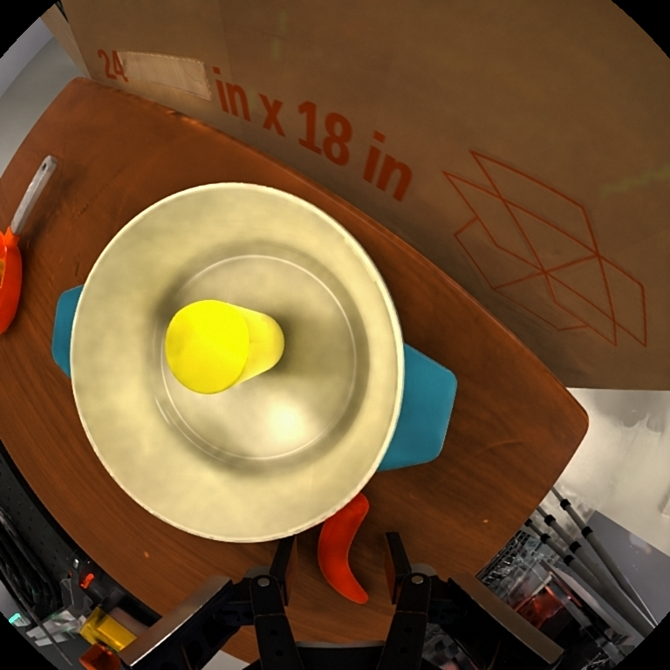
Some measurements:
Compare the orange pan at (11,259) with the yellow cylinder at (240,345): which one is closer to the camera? the yellow cylinder
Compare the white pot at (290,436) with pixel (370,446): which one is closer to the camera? pixel (370,446)
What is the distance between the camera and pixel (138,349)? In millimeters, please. 125 mm
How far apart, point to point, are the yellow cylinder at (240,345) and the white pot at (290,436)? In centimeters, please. 7.2 cm
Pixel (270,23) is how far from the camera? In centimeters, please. 8.1 cm
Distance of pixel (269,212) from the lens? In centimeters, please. 9.8 cm
